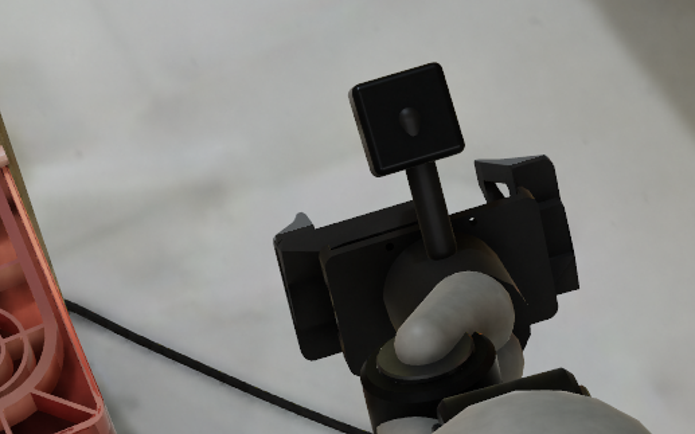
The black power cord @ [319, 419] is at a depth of 1.77 m.
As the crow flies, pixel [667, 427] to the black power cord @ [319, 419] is 0.25 m.
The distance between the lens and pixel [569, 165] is 1.86 m.
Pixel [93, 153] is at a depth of 1.88 m.
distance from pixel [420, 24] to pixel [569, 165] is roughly 0.17 m
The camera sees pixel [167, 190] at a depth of 1.87 m.
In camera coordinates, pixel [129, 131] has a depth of 1.89 m.
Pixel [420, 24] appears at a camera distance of 1.93 m.
